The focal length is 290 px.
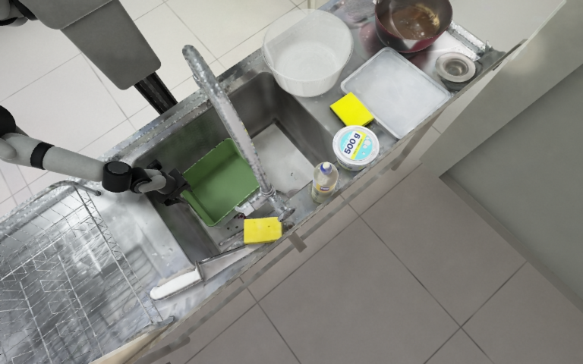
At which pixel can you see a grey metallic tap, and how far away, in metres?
[249,152], 0.359 metres

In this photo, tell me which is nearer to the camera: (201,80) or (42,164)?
(201,80)

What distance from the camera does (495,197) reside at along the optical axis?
148.9cm

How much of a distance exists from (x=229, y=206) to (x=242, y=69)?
492 mm

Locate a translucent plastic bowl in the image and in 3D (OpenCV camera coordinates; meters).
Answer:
(296, 46), at (0.017, -0.465, 1.004)

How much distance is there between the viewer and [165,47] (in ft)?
7.23

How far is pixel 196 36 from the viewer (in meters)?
2.22

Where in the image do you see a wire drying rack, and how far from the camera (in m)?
(166, 321), 0.708 m

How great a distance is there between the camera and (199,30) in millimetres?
2237

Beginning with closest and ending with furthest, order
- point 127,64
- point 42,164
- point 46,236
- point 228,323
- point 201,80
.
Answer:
1. point 201,80
2. point 42,164
3. point 46,236
4. point 127,64
5. point 228,323

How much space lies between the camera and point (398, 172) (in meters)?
1.79

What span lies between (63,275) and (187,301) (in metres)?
0.36

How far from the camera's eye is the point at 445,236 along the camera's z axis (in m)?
1.66

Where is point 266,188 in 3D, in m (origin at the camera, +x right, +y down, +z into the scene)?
(-0.043, 0.011, 0.499)

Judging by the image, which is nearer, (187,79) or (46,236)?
(46,236)

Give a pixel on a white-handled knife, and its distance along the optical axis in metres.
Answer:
(219, 262), 0.791 metres

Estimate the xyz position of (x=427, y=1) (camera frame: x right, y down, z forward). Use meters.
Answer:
(0.465, -0.615, 0.998)

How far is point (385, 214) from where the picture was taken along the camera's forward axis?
5.625 ft

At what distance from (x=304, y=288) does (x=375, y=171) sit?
812 millimetres

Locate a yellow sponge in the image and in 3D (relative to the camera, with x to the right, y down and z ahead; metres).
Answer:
[271,226], at (-0.055, 0.121, 0.799)

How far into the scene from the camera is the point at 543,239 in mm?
1404

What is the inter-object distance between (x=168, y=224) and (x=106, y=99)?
5.603ft
